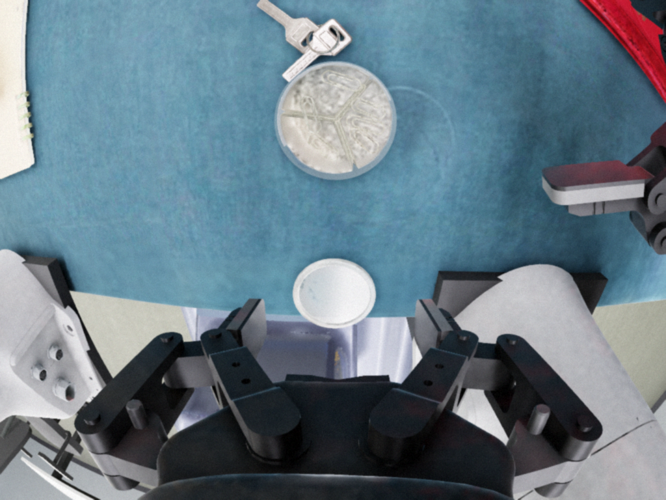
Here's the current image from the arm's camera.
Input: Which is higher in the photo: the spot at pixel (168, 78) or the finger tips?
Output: the spot at pixel (168, 78)
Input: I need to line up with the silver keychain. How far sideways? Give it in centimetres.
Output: 2.4 to the left
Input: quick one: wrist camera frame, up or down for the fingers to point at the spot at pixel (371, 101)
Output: up
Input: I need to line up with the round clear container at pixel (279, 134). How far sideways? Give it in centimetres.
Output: 3.1 to the left
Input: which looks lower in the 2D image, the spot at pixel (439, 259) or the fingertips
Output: the fingertips
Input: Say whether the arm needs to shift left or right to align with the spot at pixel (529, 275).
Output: right
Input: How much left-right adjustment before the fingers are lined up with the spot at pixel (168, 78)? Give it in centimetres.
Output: 10.7 to the left
